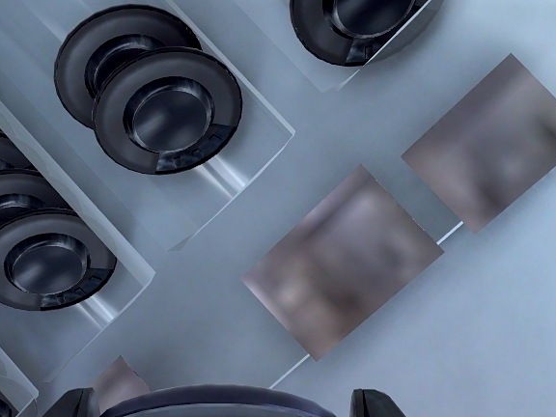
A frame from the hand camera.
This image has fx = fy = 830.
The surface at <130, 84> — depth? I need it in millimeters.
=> Judging by eye, the surface at <130, 84> is 167 mm from the camera.
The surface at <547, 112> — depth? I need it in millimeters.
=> Judging by eye, the surface at <547, 112> is 146 mm from the camera.
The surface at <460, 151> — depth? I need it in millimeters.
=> Judging by eye, the surface at <460, 151> is 152 mm from the camera.
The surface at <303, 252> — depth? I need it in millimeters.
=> Judging by eye, the surface at <303, 252> is 164 mm from the camera.
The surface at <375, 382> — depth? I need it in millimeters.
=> Judging by eye, the surface at <375, 382> is 193 mm from the camera.
